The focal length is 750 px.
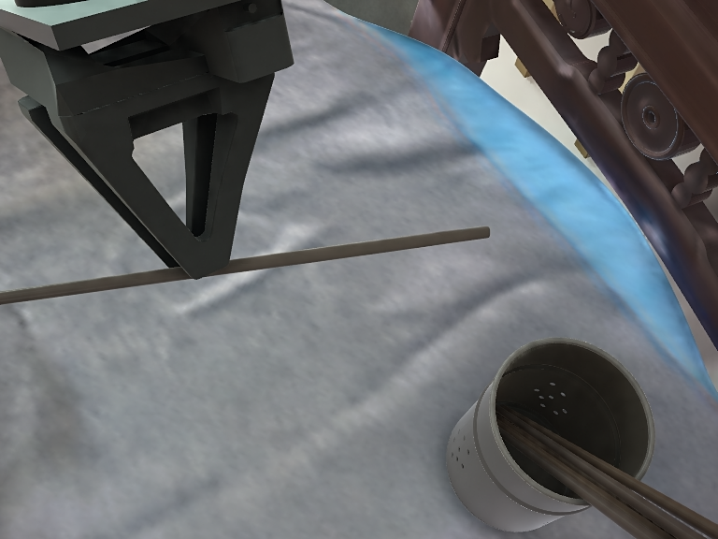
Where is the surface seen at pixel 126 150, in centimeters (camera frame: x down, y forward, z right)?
(-3.5, 22.2, -6.9)

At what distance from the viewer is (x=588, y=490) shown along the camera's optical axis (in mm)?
341

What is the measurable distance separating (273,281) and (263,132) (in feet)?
0.383

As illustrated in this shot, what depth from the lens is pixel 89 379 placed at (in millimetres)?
437

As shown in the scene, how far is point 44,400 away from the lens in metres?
0.427

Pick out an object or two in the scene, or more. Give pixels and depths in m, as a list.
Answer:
- chopstick [431, 240]: 0.333 m

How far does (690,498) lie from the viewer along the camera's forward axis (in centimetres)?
45.8

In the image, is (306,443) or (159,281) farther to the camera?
(306,443)

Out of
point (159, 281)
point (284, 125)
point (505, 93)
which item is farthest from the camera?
point (505, 93)

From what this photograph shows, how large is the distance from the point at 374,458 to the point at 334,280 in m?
0.118

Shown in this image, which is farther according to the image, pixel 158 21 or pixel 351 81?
pixel 351 81

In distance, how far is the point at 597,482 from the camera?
34.8 centimetres

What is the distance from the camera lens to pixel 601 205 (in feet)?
1.814

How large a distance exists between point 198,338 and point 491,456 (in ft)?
0.630

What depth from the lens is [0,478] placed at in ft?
1.328

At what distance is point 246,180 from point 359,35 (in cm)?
16.7

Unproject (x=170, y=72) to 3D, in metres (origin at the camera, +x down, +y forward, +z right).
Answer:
(-0.057, 0.219, -0.055)

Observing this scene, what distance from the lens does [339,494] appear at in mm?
428
